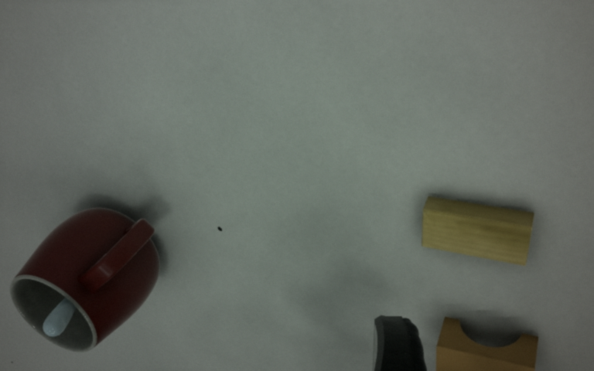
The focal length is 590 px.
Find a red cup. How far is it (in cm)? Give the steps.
Position in the image: (98, 249)
Endpoints: (49, 234), (131, 316)
Apparent span = √((131 - 49)² + (316 - 234)²) = 116 px
True span ≈ 8.6 cm
Depth = focal length × true span / apparent span = 590 × 8.6 / 116 = 43.7 cm
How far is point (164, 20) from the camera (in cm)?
34.5
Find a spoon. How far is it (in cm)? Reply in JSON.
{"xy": [54, 323], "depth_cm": 37.1}
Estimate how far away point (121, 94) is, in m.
0.39
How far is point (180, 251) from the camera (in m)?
0.47
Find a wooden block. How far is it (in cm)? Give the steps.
Position in the image: (487, 231)
Endpoints: (422, 221), (530, 239)
Apparent span = √((530 - 422)² + (239 - 221)²) = 109 px
True span ≈ 5.8 cm
Depth = focal length × true span / apparent span = 590 × 5.8 / 109 = 31.4 cm
